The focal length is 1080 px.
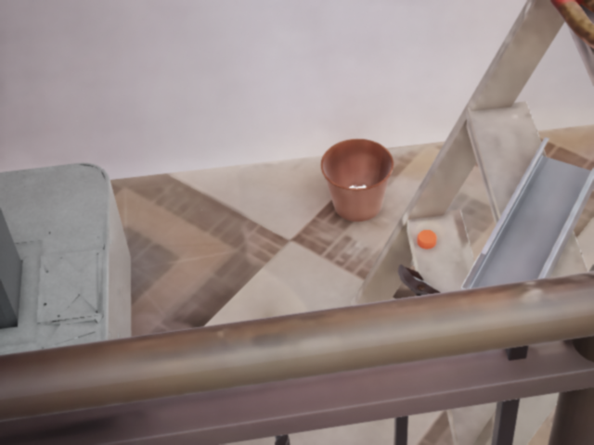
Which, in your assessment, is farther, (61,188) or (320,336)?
(61,188)

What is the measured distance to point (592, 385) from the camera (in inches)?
34.38

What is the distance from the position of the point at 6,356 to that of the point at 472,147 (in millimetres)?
792

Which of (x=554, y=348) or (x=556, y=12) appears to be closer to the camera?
(x=554, y=348)

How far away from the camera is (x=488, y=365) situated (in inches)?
34.17

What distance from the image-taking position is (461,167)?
1.527m

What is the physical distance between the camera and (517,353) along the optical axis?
864 mm

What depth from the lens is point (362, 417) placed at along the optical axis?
2.837 ft

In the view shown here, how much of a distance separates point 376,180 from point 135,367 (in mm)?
1180

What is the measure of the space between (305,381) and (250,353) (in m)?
0.086

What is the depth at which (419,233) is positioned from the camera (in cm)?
157.3

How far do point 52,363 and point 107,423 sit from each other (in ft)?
0.279

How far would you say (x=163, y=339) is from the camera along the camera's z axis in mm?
811

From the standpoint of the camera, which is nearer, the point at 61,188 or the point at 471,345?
the point at 471,345

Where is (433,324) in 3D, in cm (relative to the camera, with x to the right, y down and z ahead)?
(10.3, 7.6, 80.9)

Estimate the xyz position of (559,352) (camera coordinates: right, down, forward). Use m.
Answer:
(0.212, 0.105, 0.871)

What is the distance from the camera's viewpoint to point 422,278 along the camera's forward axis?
1.521 meters
